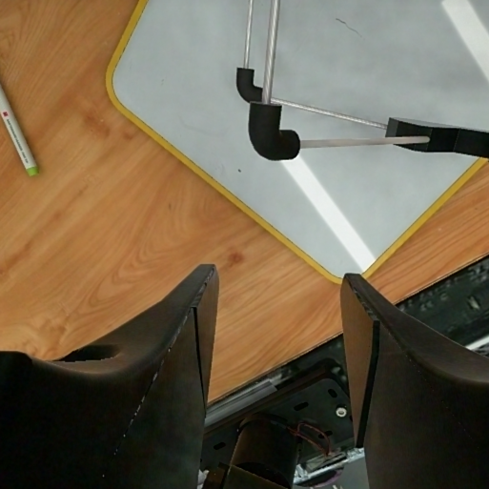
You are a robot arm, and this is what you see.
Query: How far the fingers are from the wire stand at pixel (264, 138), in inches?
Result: 1.8 in.
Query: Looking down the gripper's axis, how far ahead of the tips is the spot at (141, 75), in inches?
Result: 9.5 in.
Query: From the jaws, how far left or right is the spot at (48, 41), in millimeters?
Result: Left 194 mm.
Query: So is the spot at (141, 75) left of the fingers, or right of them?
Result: Left.
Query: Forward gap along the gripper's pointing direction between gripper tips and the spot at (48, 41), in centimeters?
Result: 27.3 cm.
